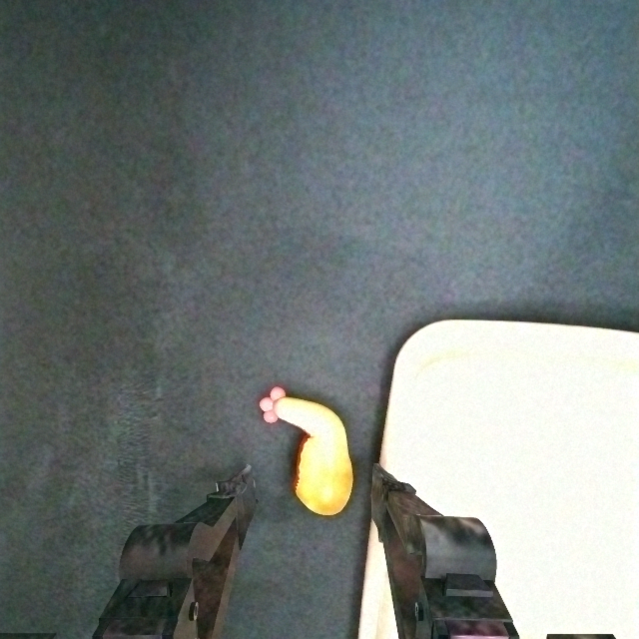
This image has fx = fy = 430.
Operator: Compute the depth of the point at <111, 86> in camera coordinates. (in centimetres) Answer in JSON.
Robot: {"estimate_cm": 17.3}
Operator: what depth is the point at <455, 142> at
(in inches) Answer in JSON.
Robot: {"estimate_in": 7.0}
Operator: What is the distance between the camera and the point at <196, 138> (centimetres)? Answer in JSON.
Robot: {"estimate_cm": 17.7}
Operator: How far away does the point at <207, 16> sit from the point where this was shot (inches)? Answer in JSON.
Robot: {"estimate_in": 6.6}
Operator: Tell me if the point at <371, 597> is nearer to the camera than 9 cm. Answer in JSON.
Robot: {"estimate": false}
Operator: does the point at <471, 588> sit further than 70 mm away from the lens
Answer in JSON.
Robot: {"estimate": true}
